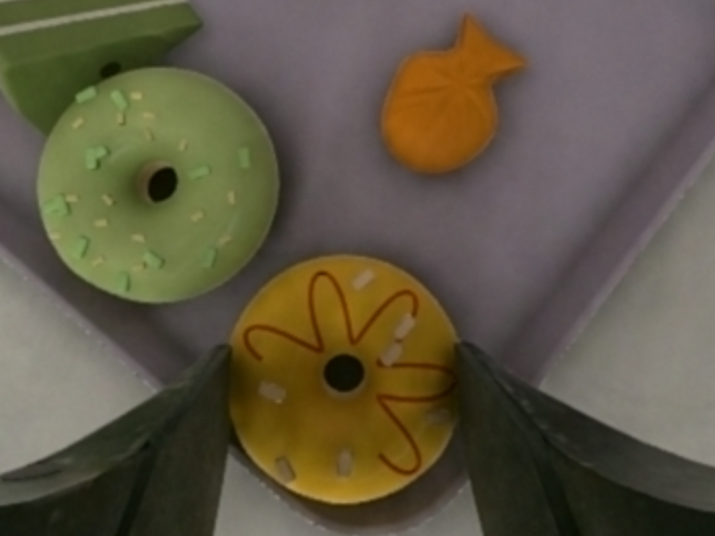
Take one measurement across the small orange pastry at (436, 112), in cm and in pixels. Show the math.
Actual size ≈ 5.0 cm
Edges: (400, 160), (495, 39)
Apparent size = √((495 - 400)² + (160 - 39)²) = 154 px
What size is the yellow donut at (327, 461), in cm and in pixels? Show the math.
Actual size ≈ 6.5 cm
Edges: (344, 254), (344, 503)
Apparent size = 503 - 254 = 249 px
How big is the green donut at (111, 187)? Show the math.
Actual size ≈ 6.6 cm
Edges: (51, 131), (264, 238)
Apparent size = √((264 - 51)² + (238 - 131)²) = 238 px
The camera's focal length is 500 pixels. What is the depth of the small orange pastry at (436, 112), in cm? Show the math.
Distance from the camera = focal length · actual size / apparent size = 500 · 5.0 / 154 = 16.2 cm
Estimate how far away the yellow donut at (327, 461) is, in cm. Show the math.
Distance from the camera = focal length · actual size / apparent size = 500 · 6.5 / 249 = 13.1 cm
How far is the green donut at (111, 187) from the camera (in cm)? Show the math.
Distance from the camera = focal length · actual size / apparent size = 500 · 6.6 / 238 = 13.9 cm
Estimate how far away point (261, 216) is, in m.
0.140
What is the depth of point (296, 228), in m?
0.161
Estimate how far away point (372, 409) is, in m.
0.132
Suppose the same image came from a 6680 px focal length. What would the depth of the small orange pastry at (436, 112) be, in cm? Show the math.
Distance from the camera = focal length · actual size / apparent size = 6680 · 5.0 / 154 = 216.9 cm
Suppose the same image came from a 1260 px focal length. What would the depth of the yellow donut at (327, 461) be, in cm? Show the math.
Distance from the camera = focal length · actual size / apparent size = 1260 · 6.5 / 249 = 32.9 cm
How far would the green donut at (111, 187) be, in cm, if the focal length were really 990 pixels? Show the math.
Distance from the camera = focal length · actual size / apparent size = 990 · 6.6 / 238 = 27.5 cm
